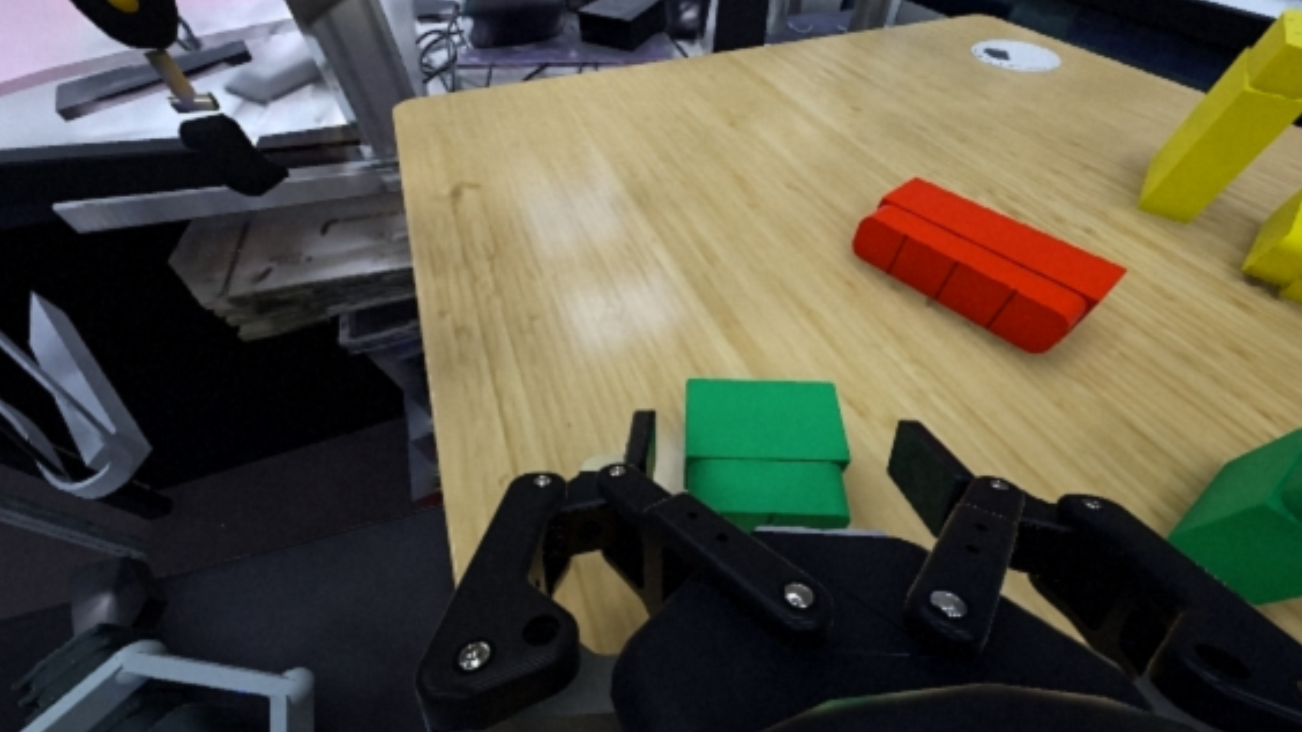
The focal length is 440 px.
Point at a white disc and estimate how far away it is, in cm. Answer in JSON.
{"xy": [1037, 58], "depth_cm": 49.6}
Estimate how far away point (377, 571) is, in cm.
25.2
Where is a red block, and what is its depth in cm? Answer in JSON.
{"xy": [1053, 273], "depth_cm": 23.0}
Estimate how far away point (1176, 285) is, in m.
0.274
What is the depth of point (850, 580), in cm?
8.5
